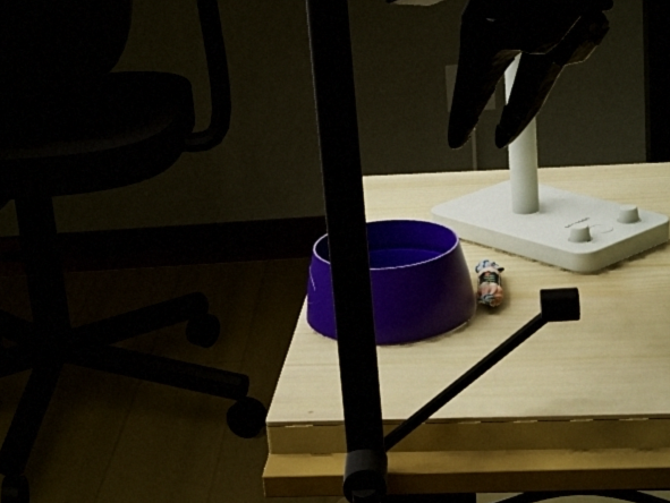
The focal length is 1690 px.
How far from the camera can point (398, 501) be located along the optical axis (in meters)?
0.837

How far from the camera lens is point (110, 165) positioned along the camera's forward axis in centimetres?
222.3

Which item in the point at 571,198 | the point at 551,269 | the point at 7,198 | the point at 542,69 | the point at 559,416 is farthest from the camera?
the point at 7,198

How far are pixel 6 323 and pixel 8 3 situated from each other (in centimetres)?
71.7

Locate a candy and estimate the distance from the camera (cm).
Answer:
(491, 287), 93.0 cm

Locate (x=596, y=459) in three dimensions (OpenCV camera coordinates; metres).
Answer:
(0.123, 0.098, 0.795)

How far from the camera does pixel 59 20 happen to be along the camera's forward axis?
83.74 inches

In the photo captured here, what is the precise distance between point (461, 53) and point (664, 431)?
0.684 feet

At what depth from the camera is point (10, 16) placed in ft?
6.976

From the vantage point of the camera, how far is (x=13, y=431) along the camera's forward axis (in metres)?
2.313

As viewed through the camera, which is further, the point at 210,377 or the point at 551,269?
the point at 210,377

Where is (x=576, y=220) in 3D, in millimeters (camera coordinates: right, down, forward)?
(145, -19, 1017)

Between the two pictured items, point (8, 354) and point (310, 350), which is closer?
point (310, 350)

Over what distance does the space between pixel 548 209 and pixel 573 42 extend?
216 millimetres

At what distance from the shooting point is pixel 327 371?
0.872 m

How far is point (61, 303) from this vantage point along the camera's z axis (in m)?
2.508

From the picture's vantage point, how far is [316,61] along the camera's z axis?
2.377ft

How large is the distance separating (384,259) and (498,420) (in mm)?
191
